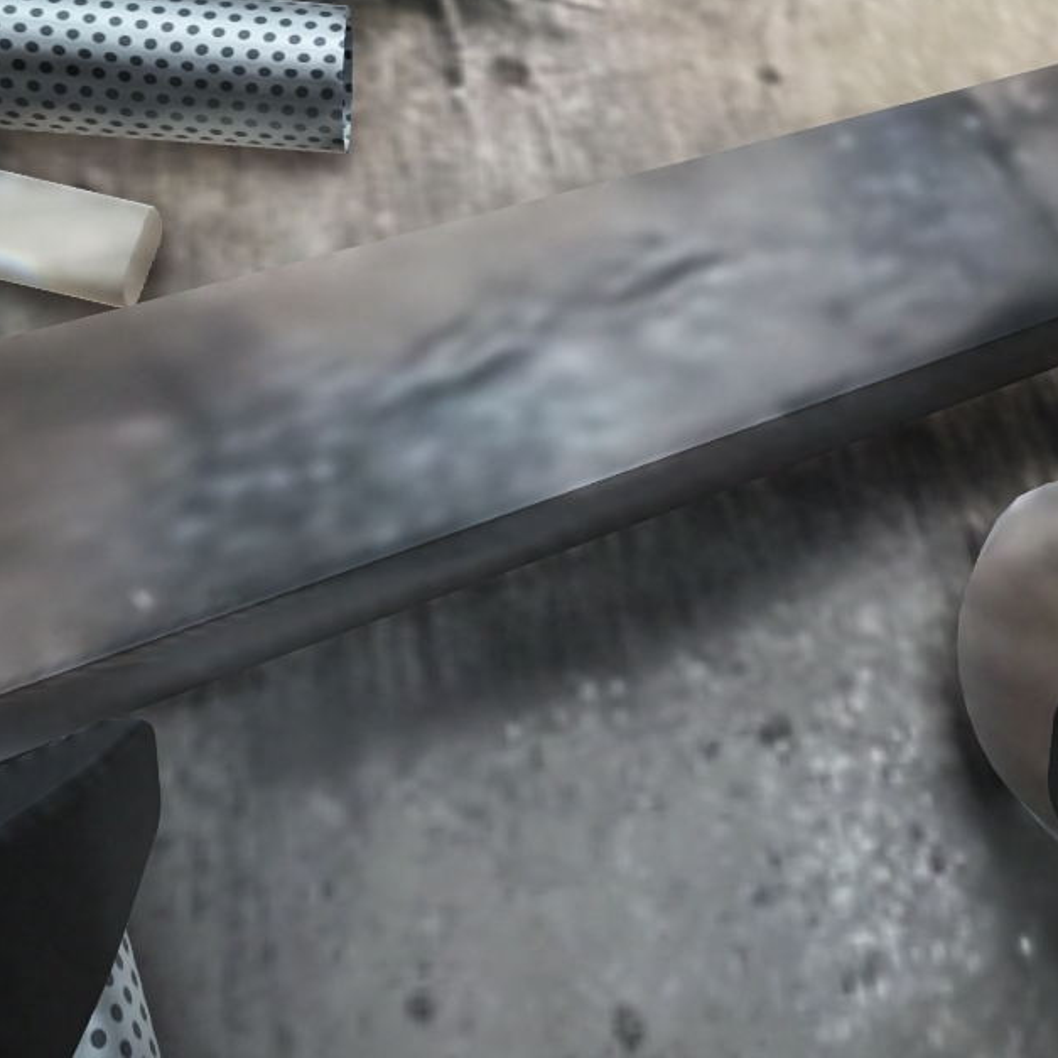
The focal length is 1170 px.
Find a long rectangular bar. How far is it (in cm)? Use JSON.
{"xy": [353, 409], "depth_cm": 21.0}
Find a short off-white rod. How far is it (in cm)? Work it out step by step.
Location: (124, 247)
Edge pixels: (43, 289), (68, 185)
Size in the image = sqrt((68 - 43)^2 + (289 - 185)^2) = 107 px
Real size: about 2.3 cm
Distance from the camera = focal length * real size / size in the image = 1170 * 2.3 / 107 = 25.1 cm
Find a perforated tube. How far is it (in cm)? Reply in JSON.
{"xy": [64, 70], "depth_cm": 24.6}
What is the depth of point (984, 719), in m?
0.222
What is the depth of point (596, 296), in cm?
22.8
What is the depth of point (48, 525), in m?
0.193
